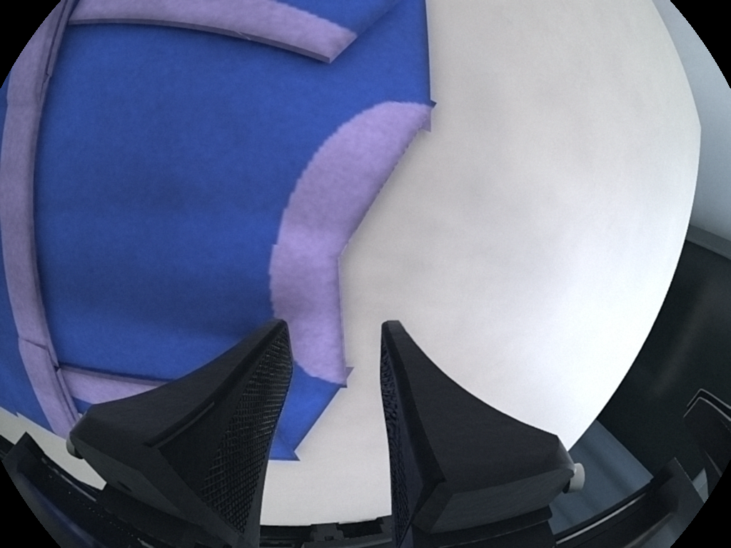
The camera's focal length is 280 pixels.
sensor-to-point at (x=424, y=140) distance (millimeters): 99
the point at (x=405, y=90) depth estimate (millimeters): 85
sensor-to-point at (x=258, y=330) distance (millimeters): 81
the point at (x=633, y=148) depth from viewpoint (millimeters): 138
